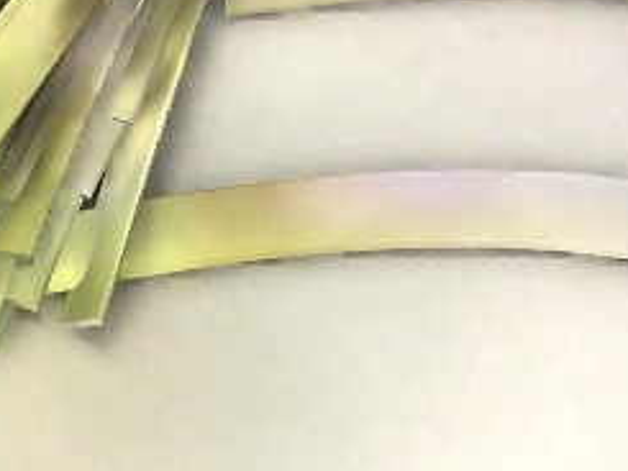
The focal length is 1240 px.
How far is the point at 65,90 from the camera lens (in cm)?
31.0

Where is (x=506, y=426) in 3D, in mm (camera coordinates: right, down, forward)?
(41, 42, 282)

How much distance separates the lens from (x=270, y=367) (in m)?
0.286

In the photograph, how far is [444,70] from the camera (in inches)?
12.79

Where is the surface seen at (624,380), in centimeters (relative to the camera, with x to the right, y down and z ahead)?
(6.6, 3.2, 28.8)

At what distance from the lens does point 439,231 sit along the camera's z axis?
0.300 m

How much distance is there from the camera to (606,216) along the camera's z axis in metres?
0.303

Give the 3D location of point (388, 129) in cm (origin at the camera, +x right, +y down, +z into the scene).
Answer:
(1.7, -2.6, 31.6)

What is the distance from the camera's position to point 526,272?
300mm

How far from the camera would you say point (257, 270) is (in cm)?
29.7

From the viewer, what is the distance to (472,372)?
0.288 metres

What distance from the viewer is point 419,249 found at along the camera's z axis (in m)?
0.301
